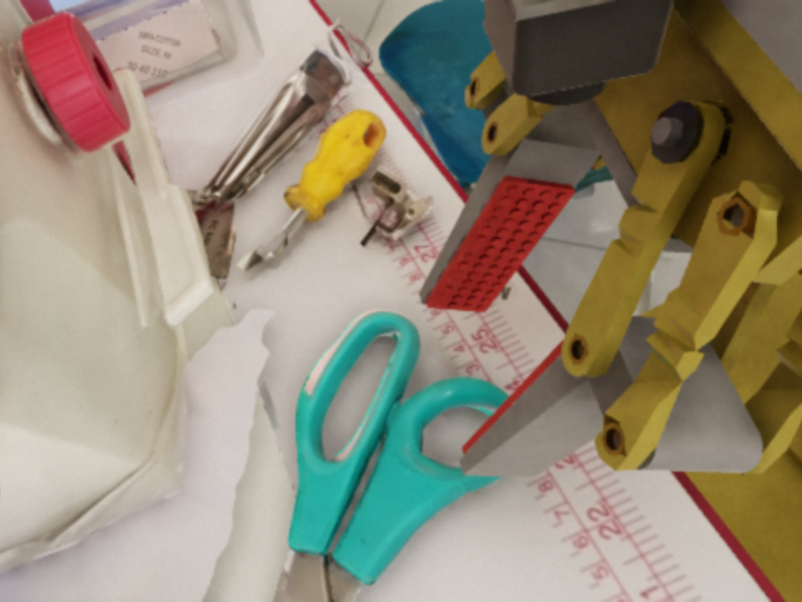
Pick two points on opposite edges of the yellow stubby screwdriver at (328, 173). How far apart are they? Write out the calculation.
Actual size ≈ 8.3 cm
Edges: (275, 257), (370, 110)
Apparent size = sqrt((370 - 275)^2 + (257 - 110)^2) = 175 px
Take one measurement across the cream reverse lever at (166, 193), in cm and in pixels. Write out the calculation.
Actual size ≈ 1.7 cm
Edges: (140, 200), (185, 189)
Apparent size = sqrt((185 - 140)^2 + (200 - 189)^2) = 46 px
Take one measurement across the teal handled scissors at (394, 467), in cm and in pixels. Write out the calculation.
Actual size ≈ 9.2 cm
Edges: (382, 576), (412, 322)
Apparent size = sqrt((412 - 382)^2 + (576 - 322)^2) = 256 px
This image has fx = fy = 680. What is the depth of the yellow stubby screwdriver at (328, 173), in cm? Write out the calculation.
Depth = focal length * actual size / apparent size = 680 * 8.3 / 175 = 32.3 cm
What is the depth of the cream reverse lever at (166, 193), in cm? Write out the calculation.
Depth = focal length * actual size / apparent size = 680 * 1.7 / 46 = 25.1 cm
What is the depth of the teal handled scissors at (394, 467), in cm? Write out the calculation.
Depth = focal length * actual size / apparent size = 680 * 9.2 / 256 = 24.4 cm
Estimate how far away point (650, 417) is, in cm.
11.7
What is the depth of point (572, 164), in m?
0.181
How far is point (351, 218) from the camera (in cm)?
31.6
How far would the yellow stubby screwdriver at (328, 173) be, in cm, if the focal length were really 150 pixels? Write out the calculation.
Depth = focal length * actual size / apparent size = 150 * 8.3 / 175 = 7.1 cm
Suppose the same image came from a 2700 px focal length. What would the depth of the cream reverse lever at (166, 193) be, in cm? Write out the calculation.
Depth = focal length * actual size / apparent size = 2700 * 1.7 / 46 = 99.8 cm
